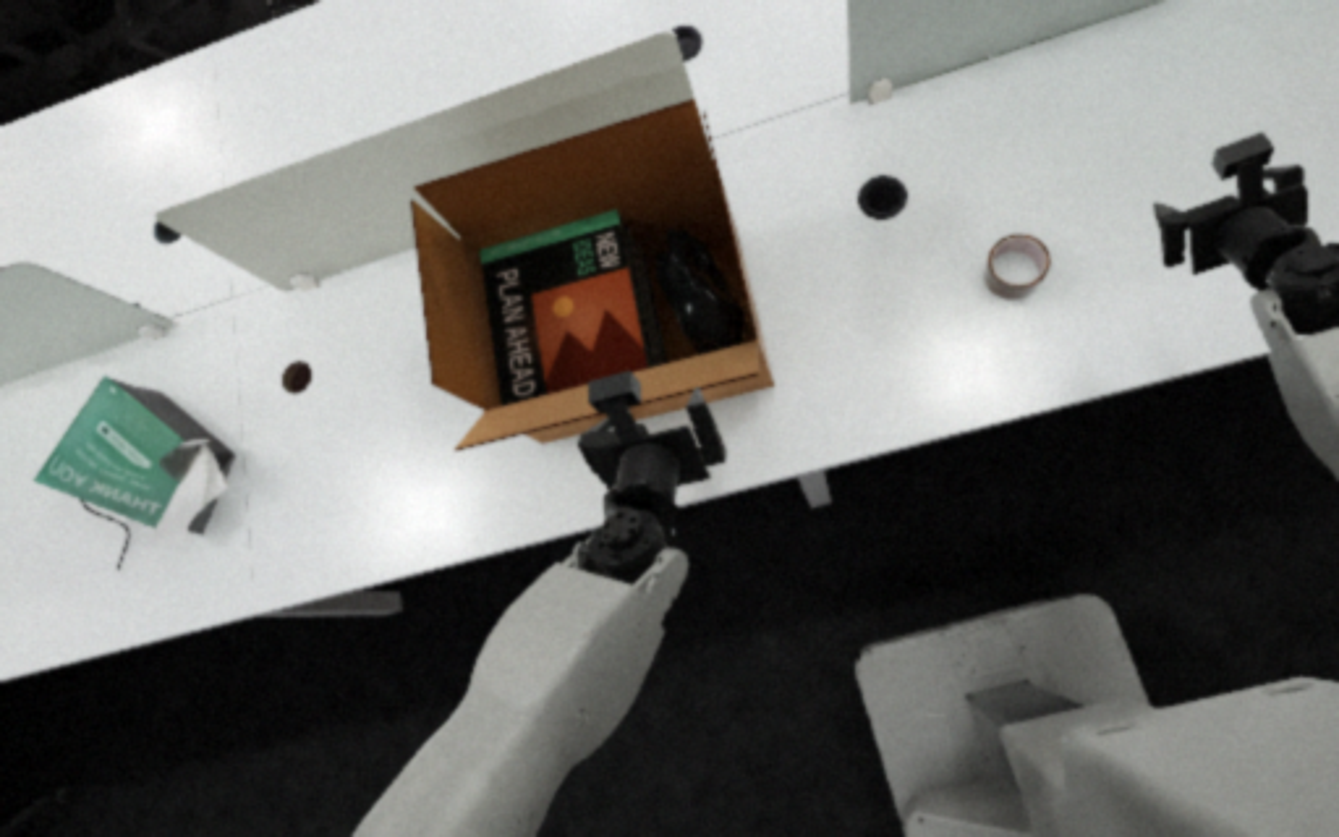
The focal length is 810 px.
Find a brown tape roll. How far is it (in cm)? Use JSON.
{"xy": [1026, 241], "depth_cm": 119.8}
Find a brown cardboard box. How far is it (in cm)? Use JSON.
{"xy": [503, 197], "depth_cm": 112.7}
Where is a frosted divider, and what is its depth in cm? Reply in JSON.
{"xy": [56, 323], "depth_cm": 145.1}
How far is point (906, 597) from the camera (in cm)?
185.7
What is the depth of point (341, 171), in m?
1.227
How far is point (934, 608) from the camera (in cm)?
183.9
